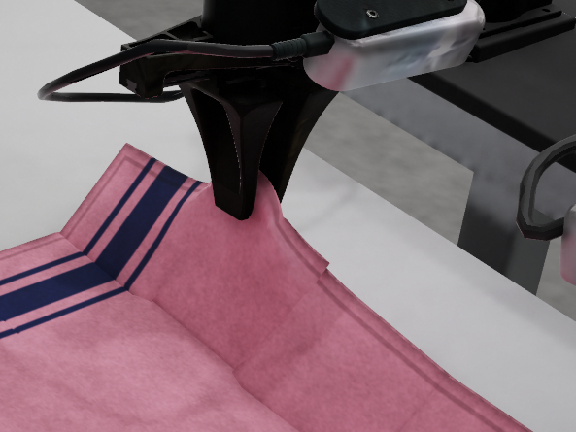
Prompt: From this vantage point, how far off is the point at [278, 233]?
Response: The point at [278, 233] has a depth from the camera of 28.5 inches.

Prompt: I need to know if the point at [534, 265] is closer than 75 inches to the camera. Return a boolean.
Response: True

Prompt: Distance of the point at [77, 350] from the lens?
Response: Looking through the camera, the point at [77, 350] is about 28.6 inches away.

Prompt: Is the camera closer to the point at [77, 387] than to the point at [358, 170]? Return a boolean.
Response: True

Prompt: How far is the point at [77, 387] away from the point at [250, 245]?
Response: Measured point to point, the point at [77, 387] and the point at [250, 245] are 4.2 inches apart.

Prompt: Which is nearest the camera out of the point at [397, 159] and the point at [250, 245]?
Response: Comparing the point at [397, 159] and the point at [250, 245], the smaller distance from the camera belongs to the point at [250, 245].

